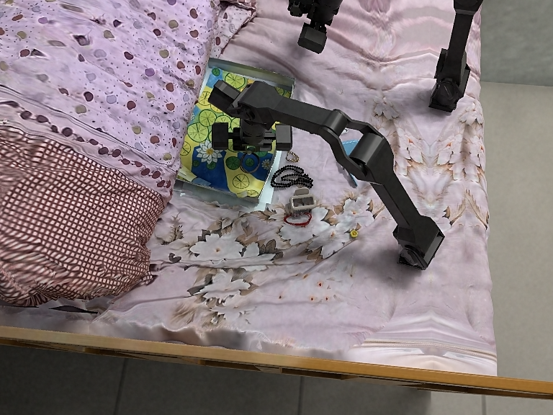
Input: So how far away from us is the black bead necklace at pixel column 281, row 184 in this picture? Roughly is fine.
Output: 1.2 m
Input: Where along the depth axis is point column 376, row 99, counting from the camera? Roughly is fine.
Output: 1.3 m
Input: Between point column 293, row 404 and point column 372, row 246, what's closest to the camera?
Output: point column 372, row 246
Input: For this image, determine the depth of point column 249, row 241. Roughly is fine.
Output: 1.2 m
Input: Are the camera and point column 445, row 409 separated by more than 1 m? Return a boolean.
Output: true
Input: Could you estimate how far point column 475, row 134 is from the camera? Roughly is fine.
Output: 1.3 m
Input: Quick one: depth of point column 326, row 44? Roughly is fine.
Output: 1.4 m
